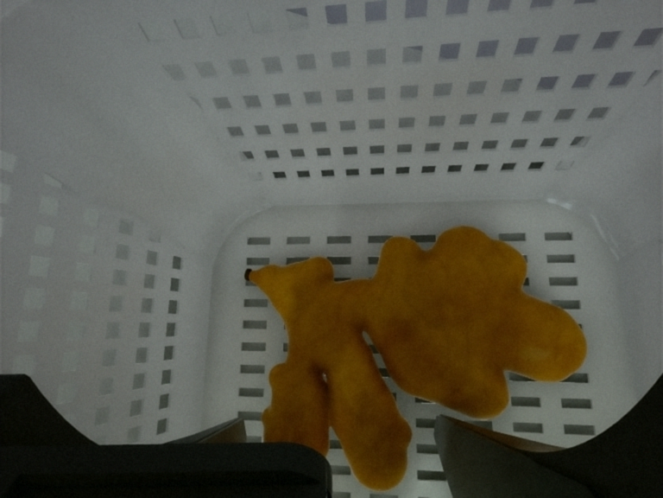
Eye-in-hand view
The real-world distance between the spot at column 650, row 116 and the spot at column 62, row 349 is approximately 21.3 cm.
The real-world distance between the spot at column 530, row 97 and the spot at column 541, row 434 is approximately 13.3 cm.
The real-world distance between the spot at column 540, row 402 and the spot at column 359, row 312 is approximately 8.6 cm.
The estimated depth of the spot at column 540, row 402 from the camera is 16.1 cm.
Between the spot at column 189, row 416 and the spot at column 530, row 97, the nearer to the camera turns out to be the spot at column 530, row 97.
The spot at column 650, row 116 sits 13.3 cm from the camera.
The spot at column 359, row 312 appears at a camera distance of 15.5 cm.
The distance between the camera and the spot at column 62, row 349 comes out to 12.3 cm.
